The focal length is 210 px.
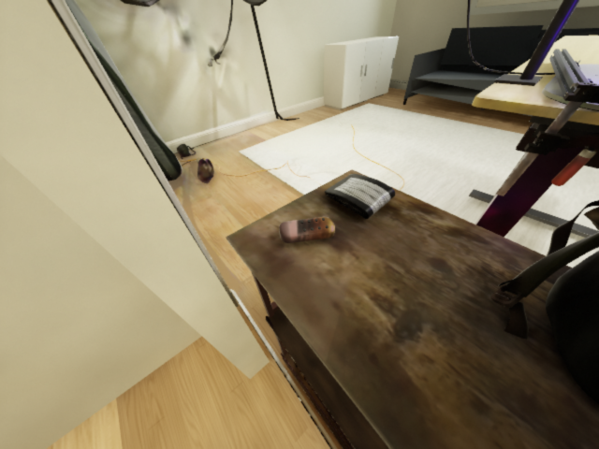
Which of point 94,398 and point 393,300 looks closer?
point 393,300

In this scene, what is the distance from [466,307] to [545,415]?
0.339 feet

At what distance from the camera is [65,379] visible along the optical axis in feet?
2.155

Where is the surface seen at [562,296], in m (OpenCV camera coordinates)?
(0.303, 0.083, 0.241)

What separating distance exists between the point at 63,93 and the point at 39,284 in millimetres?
562

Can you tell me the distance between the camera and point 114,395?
32.44 inches

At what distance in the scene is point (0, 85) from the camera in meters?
0.168

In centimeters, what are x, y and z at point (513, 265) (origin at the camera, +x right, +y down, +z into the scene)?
(31.4, 6.0, 30.7)

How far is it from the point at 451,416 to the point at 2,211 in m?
0.763

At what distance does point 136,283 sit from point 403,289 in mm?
744

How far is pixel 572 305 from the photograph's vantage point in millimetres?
226

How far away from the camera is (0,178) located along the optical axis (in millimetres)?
376

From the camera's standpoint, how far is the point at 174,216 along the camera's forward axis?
0.313 metres

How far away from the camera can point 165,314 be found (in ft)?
2.556

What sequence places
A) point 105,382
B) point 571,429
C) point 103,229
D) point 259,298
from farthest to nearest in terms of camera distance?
point 259,298
point 105,382
point 103,229
point 571,429

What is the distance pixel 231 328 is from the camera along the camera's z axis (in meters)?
0.572

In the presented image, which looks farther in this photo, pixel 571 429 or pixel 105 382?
pixel 105 382
